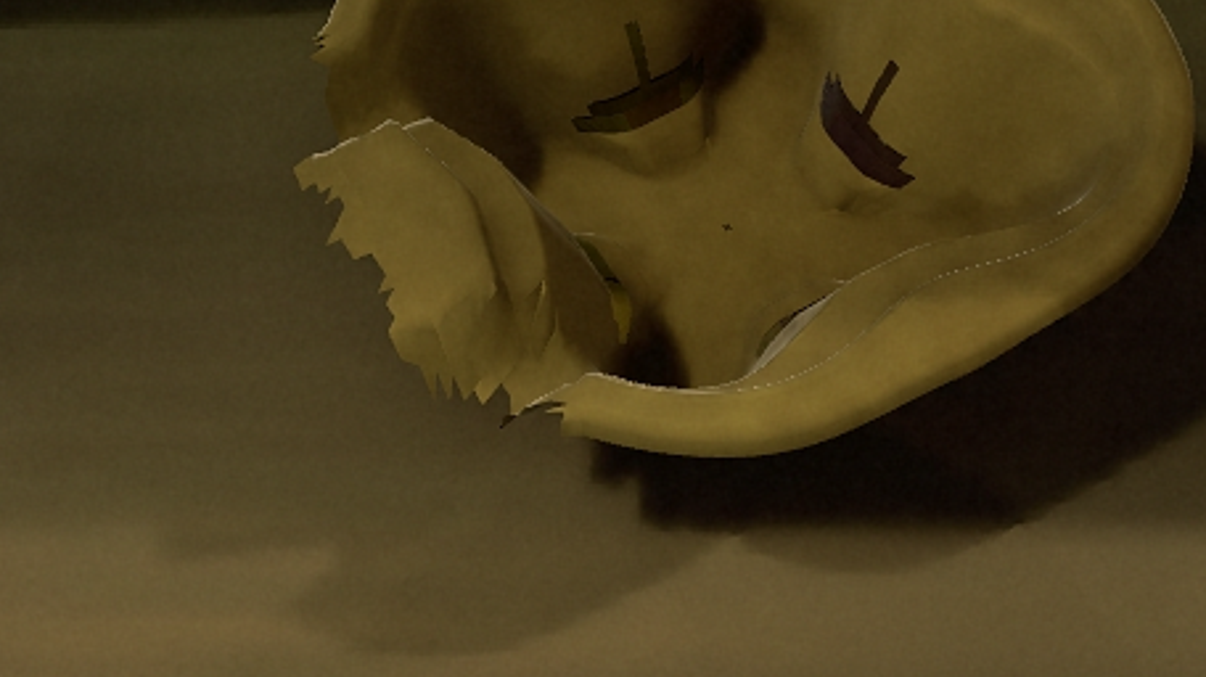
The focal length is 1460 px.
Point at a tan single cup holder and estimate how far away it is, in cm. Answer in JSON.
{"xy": [493, 189], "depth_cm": 20.1}
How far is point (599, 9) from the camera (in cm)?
23.2
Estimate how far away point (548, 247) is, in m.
0.20
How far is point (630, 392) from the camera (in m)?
0.18
